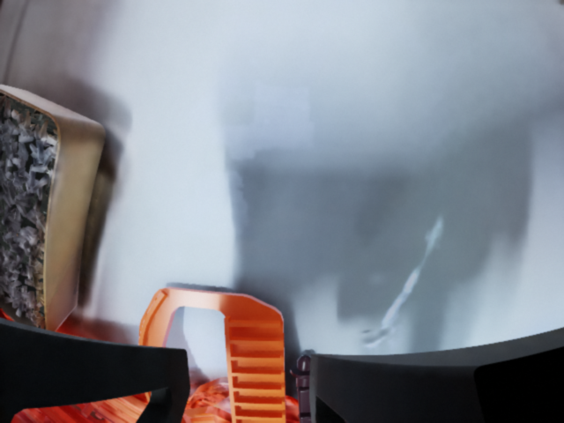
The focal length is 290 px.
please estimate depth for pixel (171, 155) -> 86 millimeters.
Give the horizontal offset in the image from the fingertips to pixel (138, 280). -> Left 45 millimeters.
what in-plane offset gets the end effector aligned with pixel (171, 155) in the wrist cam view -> Left 26 millimeters / up 65 millimeters.
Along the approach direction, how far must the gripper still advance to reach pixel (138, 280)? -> 25 millimeters.
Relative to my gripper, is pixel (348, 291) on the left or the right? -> Right.
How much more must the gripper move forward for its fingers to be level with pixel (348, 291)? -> 22 millimeters.
